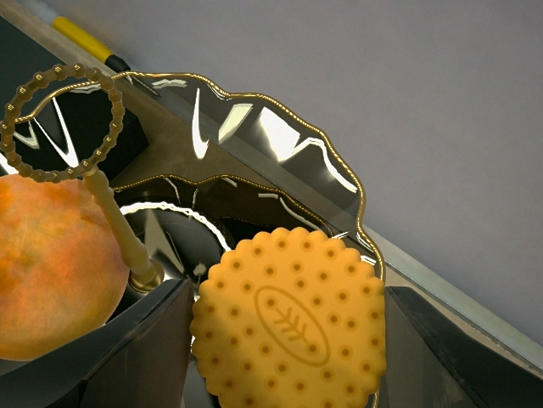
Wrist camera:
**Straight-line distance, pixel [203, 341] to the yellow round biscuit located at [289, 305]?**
21 millimeters

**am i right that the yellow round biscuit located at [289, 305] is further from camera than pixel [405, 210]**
no

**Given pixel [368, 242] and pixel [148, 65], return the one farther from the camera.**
pixel [148, 65]

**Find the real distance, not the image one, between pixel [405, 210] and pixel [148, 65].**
283 millimeters

